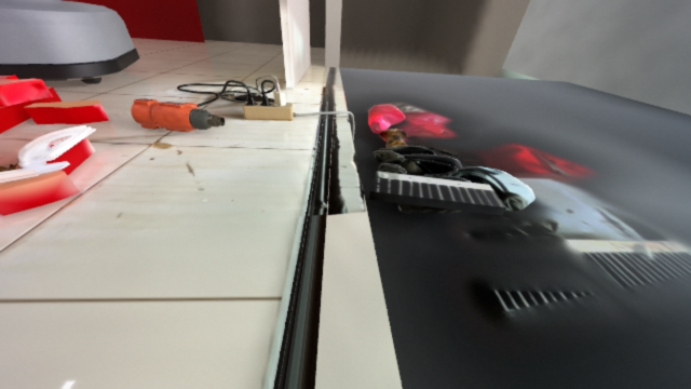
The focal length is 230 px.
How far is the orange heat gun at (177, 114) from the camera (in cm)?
61.6
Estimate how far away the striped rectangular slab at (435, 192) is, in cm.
52.0
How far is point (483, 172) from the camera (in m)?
0.779
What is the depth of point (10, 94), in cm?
60.9
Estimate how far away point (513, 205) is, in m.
0.692
